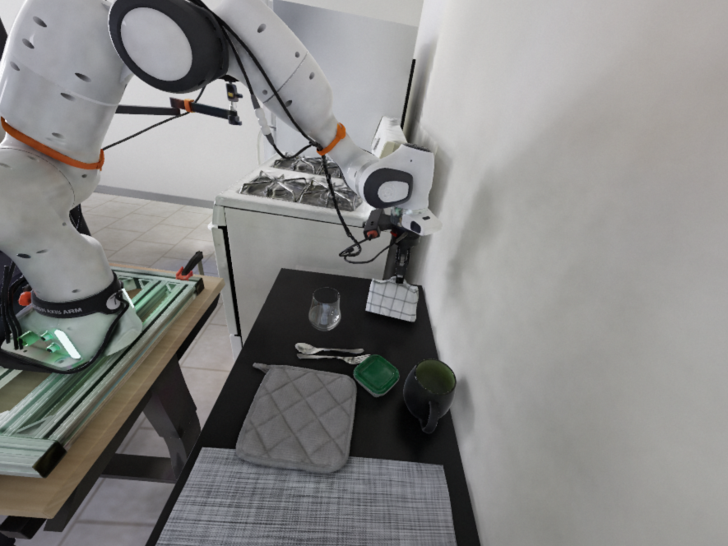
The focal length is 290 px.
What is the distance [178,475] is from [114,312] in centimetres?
67.9

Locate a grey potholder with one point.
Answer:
[296, 411]

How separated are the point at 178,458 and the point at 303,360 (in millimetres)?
579

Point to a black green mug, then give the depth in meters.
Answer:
(433, 374), 0.666 meters

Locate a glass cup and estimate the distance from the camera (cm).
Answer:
[320, 319], 76.3 cm

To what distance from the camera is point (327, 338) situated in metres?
0.793

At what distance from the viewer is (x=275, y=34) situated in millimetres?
418

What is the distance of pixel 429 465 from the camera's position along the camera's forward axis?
557 millimetres

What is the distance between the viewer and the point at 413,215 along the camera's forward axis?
0.673 metres

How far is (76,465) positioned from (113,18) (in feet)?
2.159

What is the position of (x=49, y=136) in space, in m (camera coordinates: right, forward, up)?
(-0.424, 0.419, 0.184)

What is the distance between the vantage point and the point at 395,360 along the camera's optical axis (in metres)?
0.757

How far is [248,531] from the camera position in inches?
17.79

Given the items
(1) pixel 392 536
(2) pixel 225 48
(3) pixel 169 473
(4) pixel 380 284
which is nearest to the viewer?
(2) pixel 225 48

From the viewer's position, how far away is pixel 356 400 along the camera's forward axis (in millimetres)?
653

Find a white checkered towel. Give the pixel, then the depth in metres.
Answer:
(390, 293), 0.847 metres

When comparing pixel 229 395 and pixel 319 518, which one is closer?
pixel 319 518

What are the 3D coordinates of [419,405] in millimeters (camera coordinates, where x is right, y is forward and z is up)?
(113, 585, -266)

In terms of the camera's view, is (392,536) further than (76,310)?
No

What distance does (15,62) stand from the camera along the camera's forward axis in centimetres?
37.3

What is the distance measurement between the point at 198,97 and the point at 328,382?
85.5 cm
